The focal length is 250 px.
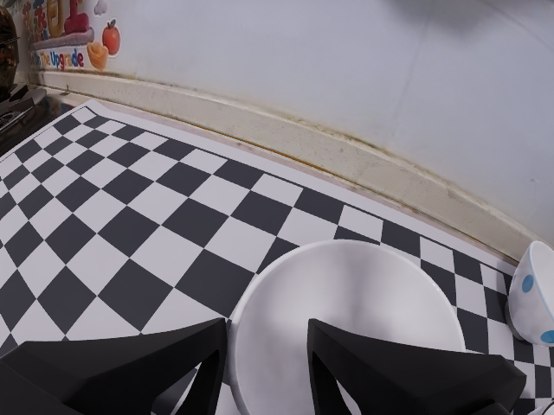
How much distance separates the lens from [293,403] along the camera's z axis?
10.2cm

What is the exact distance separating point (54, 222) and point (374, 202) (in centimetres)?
32.3

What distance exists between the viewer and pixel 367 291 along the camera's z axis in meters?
0.140

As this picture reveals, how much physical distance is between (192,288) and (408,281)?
13.7 centimetres

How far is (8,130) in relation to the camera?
0.221 metres

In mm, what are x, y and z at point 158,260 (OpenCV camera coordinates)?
(-87, 39, 167)

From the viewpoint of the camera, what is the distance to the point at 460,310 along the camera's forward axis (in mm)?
166

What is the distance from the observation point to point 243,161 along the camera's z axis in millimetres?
268

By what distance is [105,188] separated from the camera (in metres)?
0.208

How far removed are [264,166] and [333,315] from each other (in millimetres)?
174

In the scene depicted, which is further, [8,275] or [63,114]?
[63,114]

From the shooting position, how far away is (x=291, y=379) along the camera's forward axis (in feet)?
0.377

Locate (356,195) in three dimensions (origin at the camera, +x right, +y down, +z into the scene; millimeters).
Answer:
(84, -12, 254)

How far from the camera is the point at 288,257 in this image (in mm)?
115

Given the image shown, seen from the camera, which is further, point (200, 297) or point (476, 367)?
point (200, 297)

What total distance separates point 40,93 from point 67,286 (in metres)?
0.452

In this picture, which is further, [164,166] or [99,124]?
[99,124]
